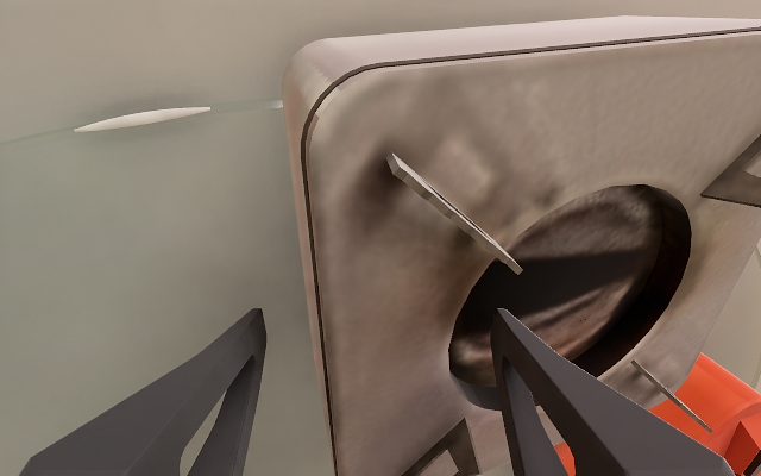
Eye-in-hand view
### Would the gripper still be short of the point at x=289, y=1 after advancing 100 mm in the direction it points? Format: JSON
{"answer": false}

### How far is the point at x=4, y=27 from my fingertips? Use millimetres. Format: JSON
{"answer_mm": 144}

### State the lateral offset of the point at x=289, y=1 with respect to the gripper tips. Use millimetres. Format: JSON Positive means right.
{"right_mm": -31}

### Tell me the sideways distance I'd have to cover to line up with the point at x=667, y=101. Use millimetres. Format: JSON Positive means right.
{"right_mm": 75}

### How much more forward travel do the fingers need to be level with the point at x=667, y=101? Use millimetres. Format: JSON
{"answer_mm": 9}

